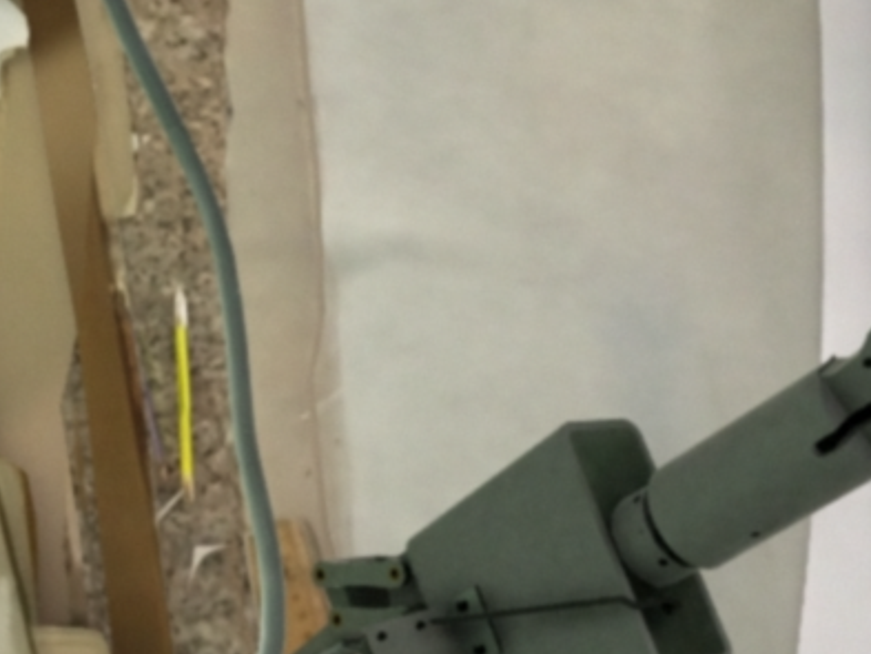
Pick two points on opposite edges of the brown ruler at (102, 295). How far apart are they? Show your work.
True size ≈ 2.9 cm
Edges: (71, 300), (128, 291)
Size in the image = √((128 - 71)² + (300 - 291)²) = 58 px
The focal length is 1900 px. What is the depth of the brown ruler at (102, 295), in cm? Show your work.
Depth = focal length · true size / size in the image = 1900 · 2.9 / 58 = 95.0 cm
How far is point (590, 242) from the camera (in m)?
0.98
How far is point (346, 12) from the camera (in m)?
1.01
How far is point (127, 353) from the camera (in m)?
0.96
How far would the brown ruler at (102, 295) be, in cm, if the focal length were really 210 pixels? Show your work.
Depth = focal length · true size / size in the image = 210 · 2.9 / 58 = 10.5 cm
